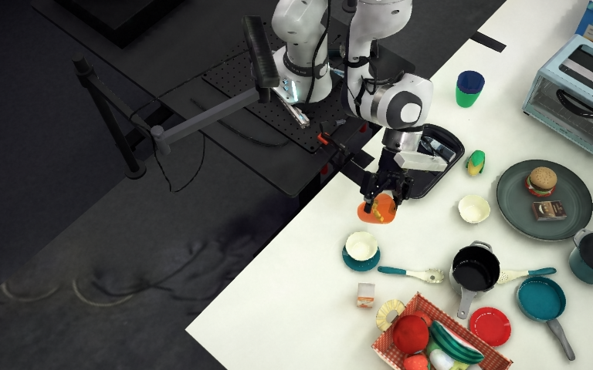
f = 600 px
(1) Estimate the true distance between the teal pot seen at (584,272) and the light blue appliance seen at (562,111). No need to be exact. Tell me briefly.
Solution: I'd say 0.5 metres.
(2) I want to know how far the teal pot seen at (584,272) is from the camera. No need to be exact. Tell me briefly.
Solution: Looks like 1.5 metres.
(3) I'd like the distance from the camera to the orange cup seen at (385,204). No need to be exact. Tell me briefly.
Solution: 1.5 metres.
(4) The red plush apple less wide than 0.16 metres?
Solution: yes
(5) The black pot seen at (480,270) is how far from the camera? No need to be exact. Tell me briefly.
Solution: It's about 1.5 metres away.
